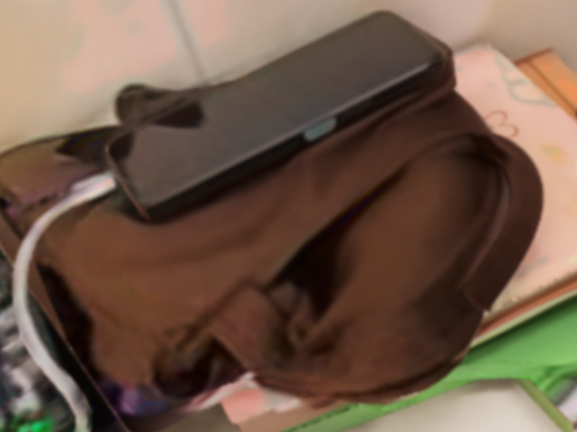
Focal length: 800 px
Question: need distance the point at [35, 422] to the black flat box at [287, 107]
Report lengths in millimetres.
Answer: about 180 millimeters

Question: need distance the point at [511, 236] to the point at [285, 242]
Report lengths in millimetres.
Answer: about 100 millimeters

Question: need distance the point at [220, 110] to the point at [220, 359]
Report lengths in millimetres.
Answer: about 132 millimeters

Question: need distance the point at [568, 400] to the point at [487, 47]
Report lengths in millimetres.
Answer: about 227 millimeters

